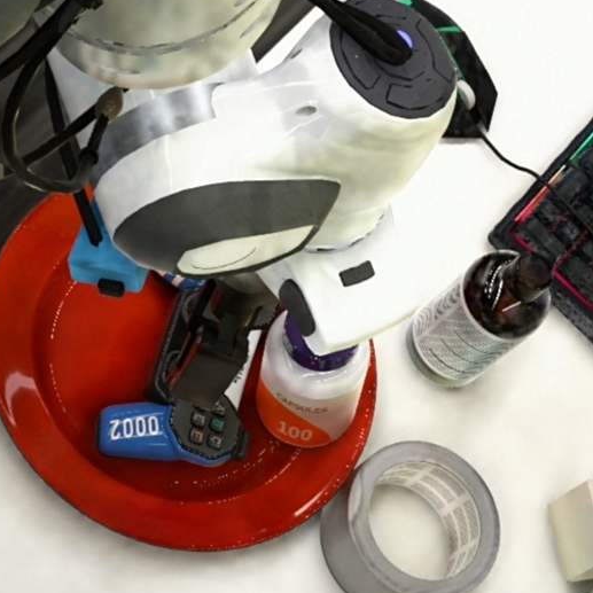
Depth check: which is nearer the camera, the spot at pixel 279,182 or the grey duct tape roll at 349,558? Use a full sentence.
Answer: The nearer to the camera, of the spot at pixel 279,182 and the grey duct tape roll at 349,558, is the spot at pixel 279,182.
Depth check: which is nearer the camera, the spot at pixel 333,215 or the dark bottle at 466,330? Use a full sentence.
Answer: The nearer to the camera, of the spot at pixel 333,215 and the dark bottle at 466,330, is the spot at pixel 333,215.
Depth check: which is nearer the camera, the spot at pixel 335,501 or the spot at pixel 209,188? Use a full sentence.
Answer: The nearer to the camera, of the spot at pixel 335,501 and the spot at pixel 209,188, is the spot at pixel 209,188.
